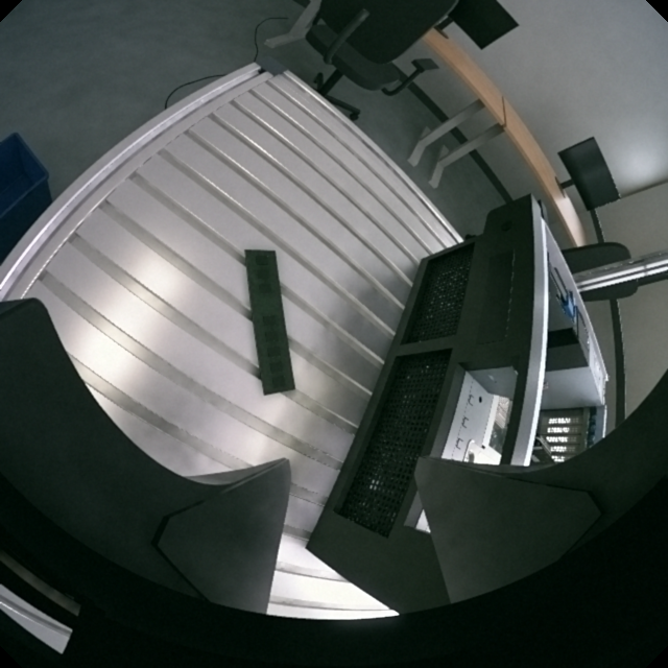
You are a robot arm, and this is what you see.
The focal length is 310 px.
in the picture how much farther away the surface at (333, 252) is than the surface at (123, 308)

13.8 cm.

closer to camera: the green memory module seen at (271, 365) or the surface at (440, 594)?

The surface at (440, 594).

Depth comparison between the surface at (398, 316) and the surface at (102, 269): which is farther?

The surface at (398, 316).

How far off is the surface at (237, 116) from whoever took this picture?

29.2 cm.

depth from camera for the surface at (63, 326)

17.8 cm.

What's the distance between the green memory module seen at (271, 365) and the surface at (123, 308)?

13.6 cm.

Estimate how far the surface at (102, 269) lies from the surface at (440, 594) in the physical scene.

33.7 cm.

